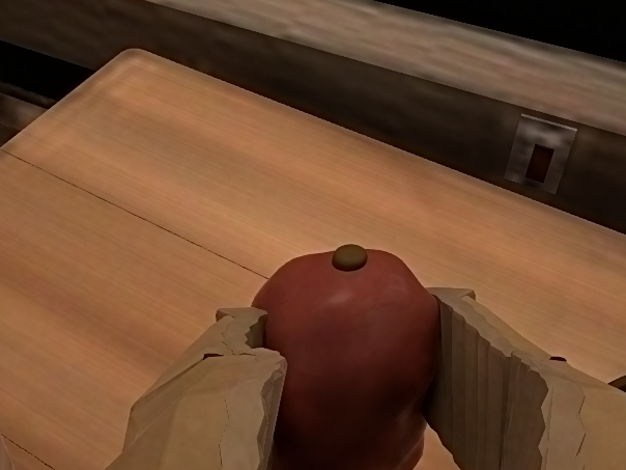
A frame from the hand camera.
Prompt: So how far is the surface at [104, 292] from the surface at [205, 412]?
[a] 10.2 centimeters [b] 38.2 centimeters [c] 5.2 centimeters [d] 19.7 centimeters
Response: [b] 38.2 centimeters

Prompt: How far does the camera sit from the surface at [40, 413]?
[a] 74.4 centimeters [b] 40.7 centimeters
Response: [b] 40.7 centimeters

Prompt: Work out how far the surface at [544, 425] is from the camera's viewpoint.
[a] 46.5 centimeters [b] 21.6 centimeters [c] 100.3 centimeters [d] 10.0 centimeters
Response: [d] 10.0 centimeters

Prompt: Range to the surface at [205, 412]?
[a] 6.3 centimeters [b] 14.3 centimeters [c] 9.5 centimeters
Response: [c] 9.5 centimeters

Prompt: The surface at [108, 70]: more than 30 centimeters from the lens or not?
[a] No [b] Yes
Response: [b] Yes

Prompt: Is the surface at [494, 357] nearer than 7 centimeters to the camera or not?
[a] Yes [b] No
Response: [b] No

